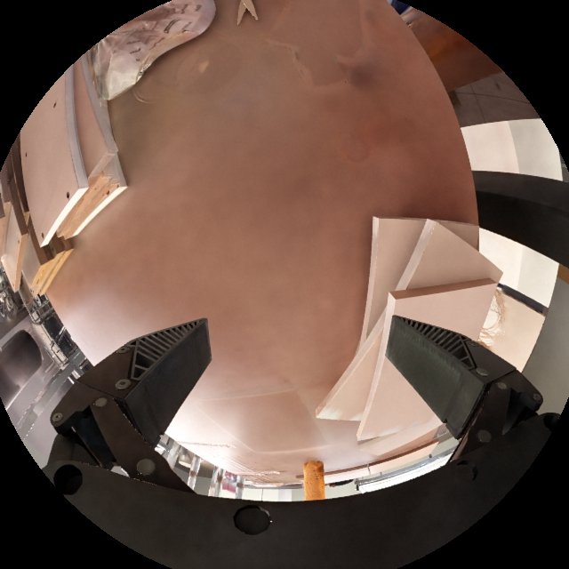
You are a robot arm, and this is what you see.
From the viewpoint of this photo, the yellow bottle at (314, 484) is 42.3 cm away.
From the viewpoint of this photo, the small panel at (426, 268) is 16.5 cm away.
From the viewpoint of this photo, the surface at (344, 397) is 24.6 cm away.
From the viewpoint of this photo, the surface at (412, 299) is 16.2 cm away.
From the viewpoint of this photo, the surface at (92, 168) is 12.7 cm away.
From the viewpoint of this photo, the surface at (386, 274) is 20.2 cm away.
